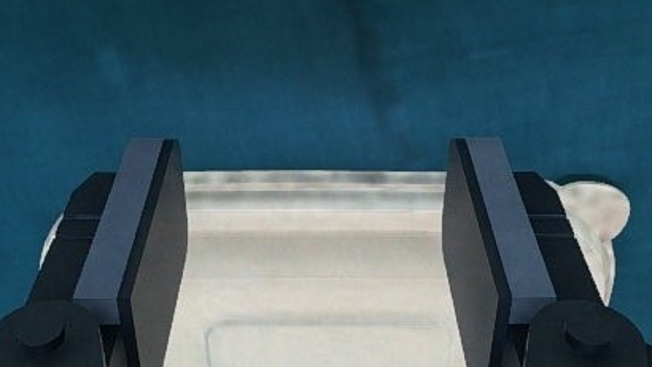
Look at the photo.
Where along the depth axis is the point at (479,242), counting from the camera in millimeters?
Maybe 113 mm.

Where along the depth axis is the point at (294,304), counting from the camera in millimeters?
Maybe 192 mm.

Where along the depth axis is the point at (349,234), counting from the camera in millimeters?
Maybe 188 mm.

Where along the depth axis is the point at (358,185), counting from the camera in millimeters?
Maybe 177 mm.

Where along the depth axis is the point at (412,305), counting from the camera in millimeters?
Maybe 193 mm.

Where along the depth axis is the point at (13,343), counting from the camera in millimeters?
Maybe 95 mm.

